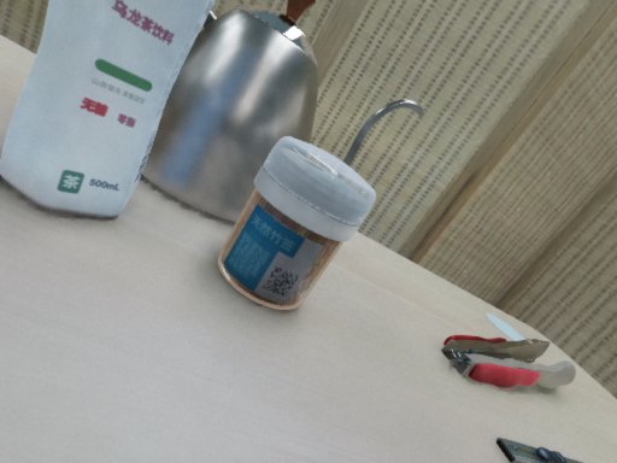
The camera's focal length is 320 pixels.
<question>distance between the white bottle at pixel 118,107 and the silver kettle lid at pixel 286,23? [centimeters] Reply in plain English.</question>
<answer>Straight-line distance, the white bottle at pixel 118,107 to the silver kettle lid at pixel 286,23: 15.9 centimetres.</answer>
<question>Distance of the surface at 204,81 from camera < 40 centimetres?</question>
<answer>Yes</answer>
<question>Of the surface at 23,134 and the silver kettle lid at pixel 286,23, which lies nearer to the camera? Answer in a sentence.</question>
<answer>Between the silver kettle lid at pixel 286,23 and the surface at 23,134, the nearer to the camera turns out to be the surface at 23,134.</answer>
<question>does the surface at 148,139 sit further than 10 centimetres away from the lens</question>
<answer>Yes</answer>
